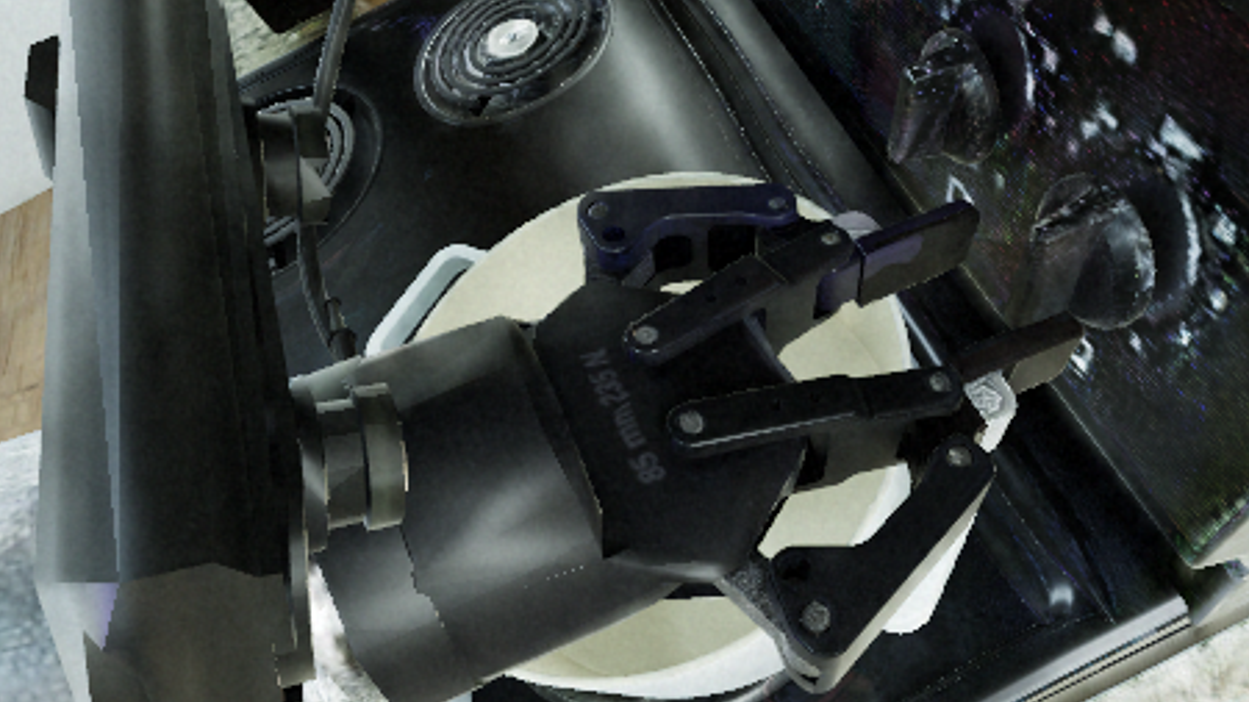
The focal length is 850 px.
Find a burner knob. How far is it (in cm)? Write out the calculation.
Pixel: (1106, 264)
Endpoints: (1024, 252), (1151, 252)
Apparent span = 1151 - 1024 = 127 px
True span ~ 3.0 cm
Distance from the camera = focal length * true span / apparent span = 850 * 3.0 / 127 = 20.1 cm
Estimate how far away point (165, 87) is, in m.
0.12
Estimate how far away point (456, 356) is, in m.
0.17
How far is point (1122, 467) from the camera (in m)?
0.28
